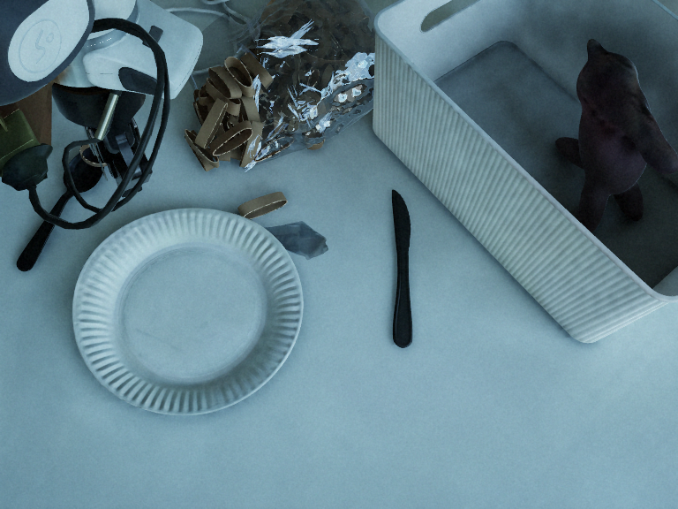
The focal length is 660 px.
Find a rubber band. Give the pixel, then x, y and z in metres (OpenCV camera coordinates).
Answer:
[236,103], at (-0.112, -0.164, 0.722)

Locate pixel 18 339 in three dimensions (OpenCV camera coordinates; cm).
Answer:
(-31.0, 8.2, 64.1)

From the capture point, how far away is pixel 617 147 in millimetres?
674

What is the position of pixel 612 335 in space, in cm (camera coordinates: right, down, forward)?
(28.8, 8.5, 69.9)

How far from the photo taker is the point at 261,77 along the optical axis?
0.712m

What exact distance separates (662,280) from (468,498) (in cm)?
32.2

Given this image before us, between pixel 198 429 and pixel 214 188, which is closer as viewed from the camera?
pixel 198 429

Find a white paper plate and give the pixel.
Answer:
[185,343]

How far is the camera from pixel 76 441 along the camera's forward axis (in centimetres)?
60.4

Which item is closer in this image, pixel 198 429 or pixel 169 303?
pixel 198 429

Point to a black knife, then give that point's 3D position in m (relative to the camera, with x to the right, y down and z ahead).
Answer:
[402,334], at (0.064, 0.081, 0.675)

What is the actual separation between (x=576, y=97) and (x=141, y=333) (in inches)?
23.29

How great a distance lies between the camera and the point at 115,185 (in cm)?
72.8

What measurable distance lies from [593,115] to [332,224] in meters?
0.294

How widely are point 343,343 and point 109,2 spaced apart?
375 millimetres

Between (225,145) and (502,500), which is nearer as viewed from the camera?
(502,500)

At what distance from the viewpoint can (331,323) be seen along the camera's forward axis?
67.7 centimetres

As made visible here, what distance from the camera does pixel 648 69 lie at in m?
0.739

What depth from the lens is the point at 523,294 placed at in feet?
2.334

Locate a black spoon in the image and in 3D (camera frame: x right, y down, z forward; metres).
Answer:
[33,252], at (-0.312, -0.002, 0.677)

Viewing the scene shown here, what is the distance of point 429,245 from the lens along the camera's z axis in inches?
28.69
